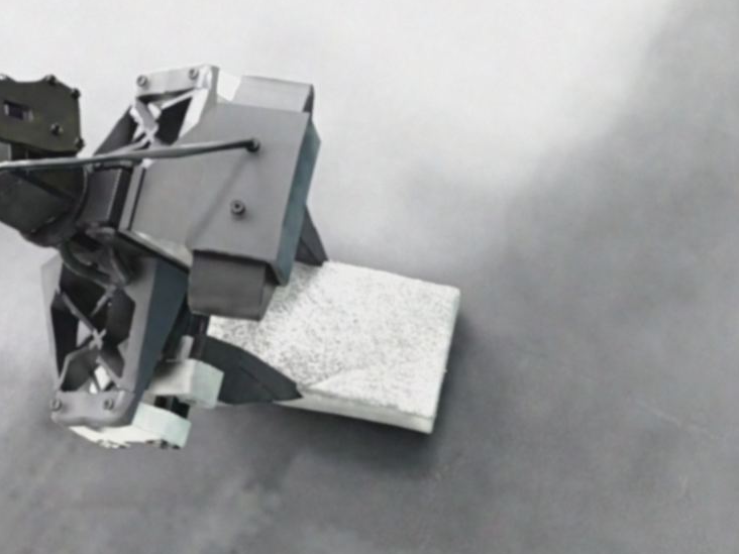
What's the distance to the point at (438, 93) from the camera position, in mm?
996 mm or so.
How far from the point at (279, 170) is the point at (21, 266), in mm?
Somewhere around 230 mm.
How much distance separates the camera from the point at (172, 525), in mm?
Somewhere near 937 mm.
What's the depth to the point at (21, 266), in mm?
967 mm, roughly.
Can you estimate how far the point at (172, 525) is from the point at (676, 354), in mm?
Close to 228 mm.
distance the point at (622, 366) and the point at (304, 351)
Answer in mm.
Somewhere around 140 mm.
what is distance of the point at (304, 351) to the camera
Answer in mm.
The camera is 933 mm from the point at (304, 351).
